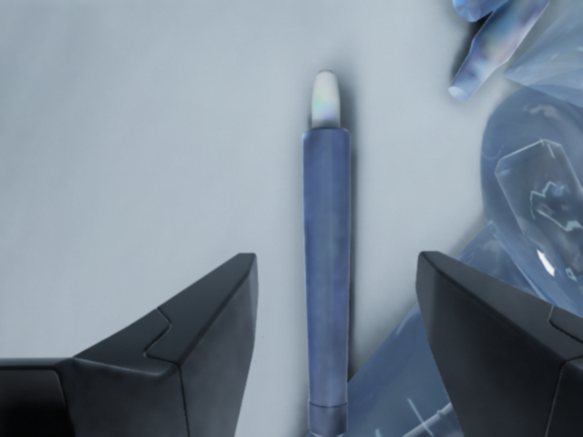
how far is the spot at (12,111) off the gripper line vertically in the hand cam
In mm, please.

25 up

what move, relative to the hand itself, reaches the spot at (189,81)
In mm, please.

49 left; 35 up; 80 forward

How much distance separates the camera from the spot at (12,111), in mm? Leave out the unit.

167

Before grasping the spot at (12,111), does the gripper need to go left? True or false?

true

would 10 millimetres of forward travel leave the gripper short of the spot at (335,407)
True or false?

true

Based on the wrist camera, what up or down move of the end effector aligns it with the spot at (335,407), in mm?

63 down

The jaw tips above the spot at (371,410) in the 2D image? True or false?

true

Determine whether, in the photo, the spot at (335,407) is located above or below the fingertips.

below

